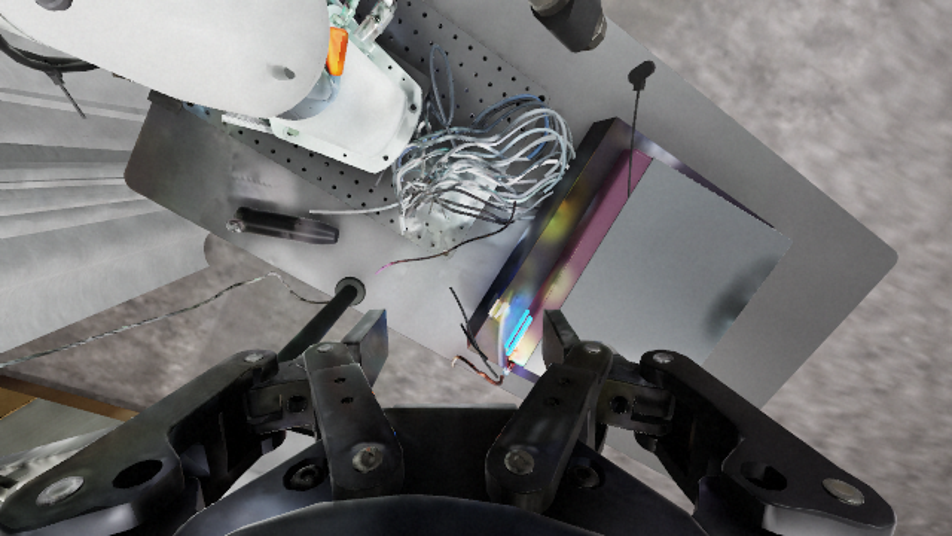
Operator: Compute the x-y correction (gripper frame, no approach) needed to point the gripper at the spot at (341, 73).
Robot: 0.140m left; 0.172m up
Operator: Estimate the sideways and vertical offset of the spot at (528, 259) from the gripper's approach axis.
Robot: 0.083m right; 0.056m down
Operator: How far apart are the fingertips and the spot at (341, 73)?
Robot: approx. 0.367m
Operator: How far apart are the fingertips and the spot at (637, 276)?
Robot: approx. 0.433m
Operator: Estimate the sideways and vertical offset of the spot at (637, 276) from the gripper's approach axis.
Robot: 0.230m right; 0.071m down
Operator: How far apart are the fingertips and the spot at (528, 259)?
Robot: approx. 0.409m
